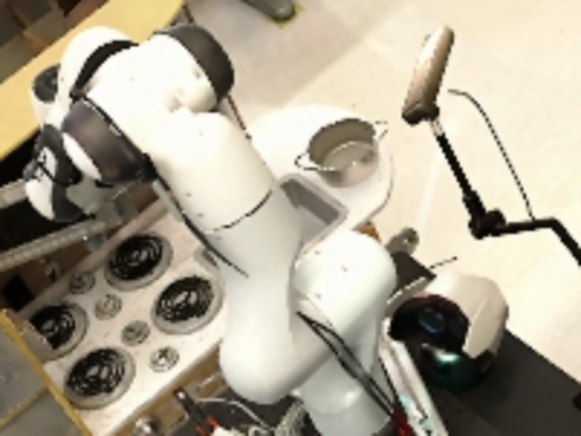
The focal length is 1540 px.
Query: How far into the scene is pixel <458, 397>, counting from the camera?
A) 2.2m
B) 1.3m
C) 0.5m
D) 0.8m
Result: A) 2.2m
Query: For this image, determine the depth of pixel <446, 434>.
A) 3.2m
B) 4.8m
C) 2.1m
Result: C) 2.1m
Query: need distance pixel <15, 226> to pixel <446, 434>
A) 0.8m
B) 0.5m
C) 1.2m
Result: A) 0.8m
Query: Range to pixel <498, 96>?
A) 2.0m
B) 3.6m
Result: B) 3.6m
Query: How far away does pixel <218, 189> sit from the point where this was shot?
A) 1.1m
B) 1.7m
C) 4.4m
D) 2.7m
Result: B) 1.7m
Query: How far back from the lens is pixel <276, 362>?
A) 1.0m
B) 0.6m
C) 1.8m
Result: C) 1.8m
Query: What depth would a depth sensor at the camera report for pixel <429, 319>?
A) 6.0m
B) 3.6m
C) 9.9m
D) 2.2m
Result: D) 2.2m
